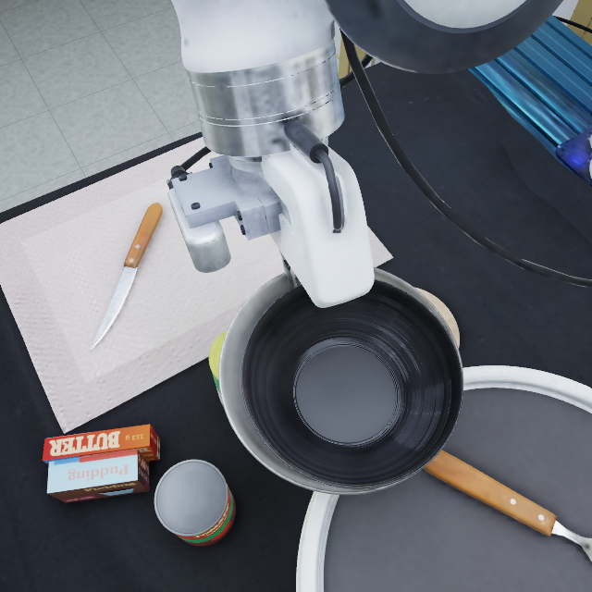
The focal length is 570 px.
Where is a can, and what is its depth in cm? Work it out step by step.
Position in the image: (201, 499)
Endpoints: (160, 521), (228, 487)
Size in the image = √((228 − 160)² + (521 − 487)²) = 76 px
Actual size ≈ 6.3 cm
Distance from the camera = focal length × actual size / size in the image = 570 × 6.3 / 76 = 47.2 cm
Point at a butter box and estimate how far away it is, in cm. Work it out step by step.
Position in the image: (101, 443)
Endpoints: (43, 446), (159, 442)
Size in the image = √((159 − 43)² + (446 − 442)²) = 116 px
Actual size ≈ 10.8 cm
Distance from the camera = focal length × actual size / size in the image = 570 × 10.8 / 116 = 53.1 cm
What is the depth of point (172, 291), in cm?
68.5
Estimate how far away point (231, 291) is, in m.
0.685
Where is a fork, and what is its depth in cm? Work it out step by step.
Position in the image: (519, 511)
Endpoints: (507, 515), (519, 493)
Size in the image = √((519 − 507)² + (515 − 493)²) = 25 px
Actual size ≈ 1.7 cm
Distance from the camera = focal length × actual size / size in the image = 570 × 1.7 / 25 = 38.8 cm
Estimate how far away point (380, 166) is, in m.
0.789
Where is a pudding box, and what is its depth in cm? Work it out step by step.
Position in the image: (94, 476)
Endpoints: (47, 483), (148, 469)
Size in the image = √((148 − 47)² + (483 − 469)²) = 102 px
Actual size ≈ 9.3 cm
Distance from the camera = focal length × actual size / size in the image = 570 × 9.3 / 102 = 52.0 cm
